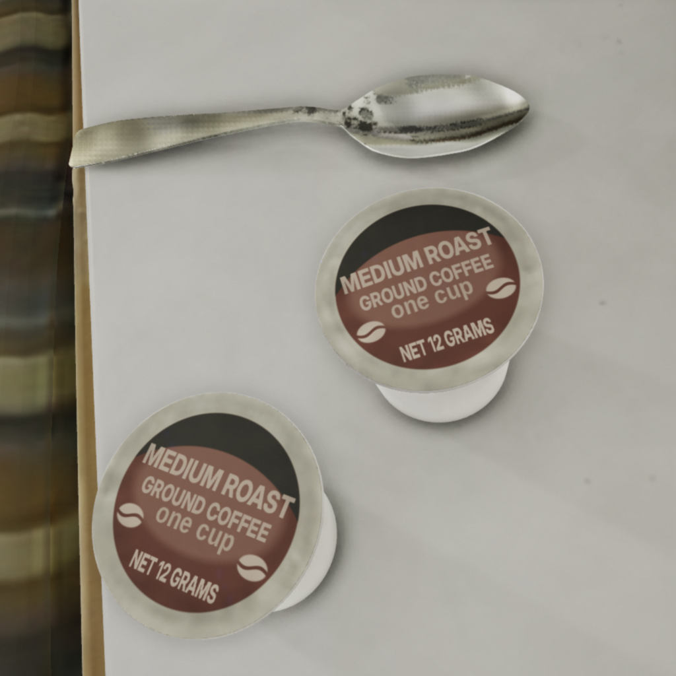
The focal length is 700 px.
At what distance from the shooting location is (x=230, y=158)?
23.7 cm

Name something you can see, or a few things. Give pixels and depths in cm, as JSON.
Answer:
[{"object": "coffee pod", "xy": [245, 476], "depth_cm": 14.4}, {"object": "silver spoon", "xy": [430, 125], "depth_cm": 22.4}]

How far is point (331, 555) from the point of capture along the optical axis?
0.572 feet

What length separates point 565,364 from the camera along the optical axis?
0.614ft

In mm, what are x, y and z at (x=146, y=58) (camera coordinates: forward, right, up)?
(263, -72, 105)

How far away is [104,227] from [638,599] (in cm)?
19.2

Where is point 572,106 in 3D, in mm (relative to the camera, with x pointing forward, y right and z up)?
(218, 73, 72)

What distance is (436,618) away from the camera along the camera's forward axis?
169mm

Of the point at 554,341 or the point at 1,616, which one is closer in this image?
the point at 554,341

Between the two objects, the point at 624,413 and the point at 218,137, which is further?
the point at 218,137

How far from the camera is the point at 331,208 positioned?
22.1 cm

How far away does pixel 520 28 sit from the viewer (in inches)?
9.21

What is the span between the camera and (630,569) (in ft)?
0.542

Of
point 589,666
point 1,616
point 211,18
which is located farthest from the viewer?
point 211,18

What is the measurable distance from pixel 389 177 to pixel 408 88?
0.031 m

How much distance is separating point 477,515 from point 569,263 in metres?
0.075

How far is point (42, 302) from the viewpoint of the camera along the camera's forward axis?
0.300 metres

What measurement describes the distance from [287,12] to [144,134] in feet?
0.234
